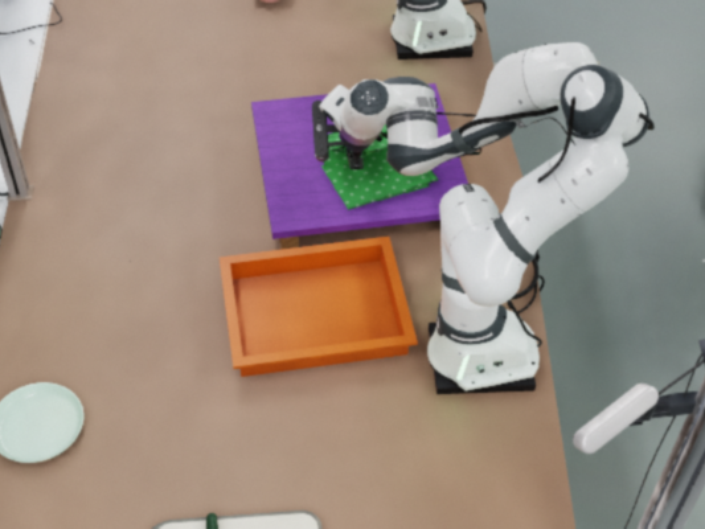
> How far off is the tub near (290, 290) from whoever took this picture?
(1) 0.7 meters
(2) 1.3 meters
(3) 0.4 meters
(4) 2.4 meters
4
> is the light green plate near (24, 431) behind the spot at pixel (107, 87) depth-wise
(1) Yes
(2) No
2
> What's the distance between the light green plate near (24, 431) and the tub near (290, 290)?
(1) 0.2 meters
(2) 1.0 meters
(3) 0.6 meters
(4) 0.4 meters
3
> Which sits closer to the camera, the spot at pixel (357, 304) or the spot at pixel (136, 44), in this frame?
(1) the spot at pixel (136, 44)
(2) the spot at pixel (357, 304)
2
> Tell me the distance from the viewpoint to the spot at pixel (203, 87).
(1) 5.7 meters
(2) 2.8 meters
2
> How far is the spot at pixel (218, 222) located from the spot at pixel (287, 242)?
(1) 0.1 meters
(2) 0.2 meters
2
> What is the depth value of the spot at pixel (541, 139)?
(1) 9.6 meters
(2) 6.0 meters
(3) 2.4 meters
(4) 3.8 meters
4
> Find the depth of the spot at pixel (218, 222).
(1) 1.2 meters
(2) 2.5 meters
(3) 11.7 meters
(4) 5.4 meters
2
